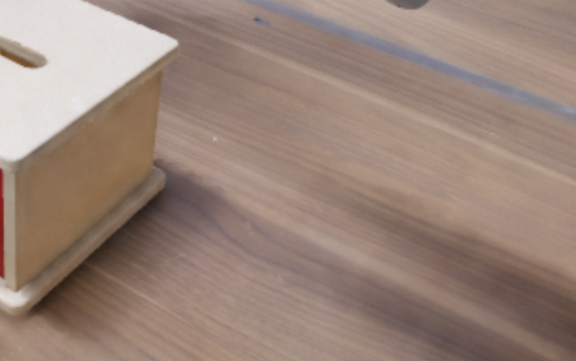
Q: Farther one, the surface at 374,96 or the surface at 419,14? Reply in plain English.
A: The surface at 419,14 is deeper.
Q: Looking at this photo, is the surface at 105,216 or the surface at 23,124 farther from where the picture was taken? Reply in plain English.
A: I think the surface at 105,216.
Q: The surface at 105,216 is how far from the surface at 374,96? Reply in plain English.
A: Looks like 26.7 cm.
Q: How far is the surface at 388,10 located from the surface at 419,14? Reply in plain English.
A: That's roughly 2.9 cm.
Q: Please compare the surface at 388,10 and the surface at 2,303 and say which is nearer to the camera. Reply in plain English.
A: That would be the surface at 2,303.
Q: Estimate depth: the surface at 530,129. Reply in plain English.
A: Close to 72.2 cm.
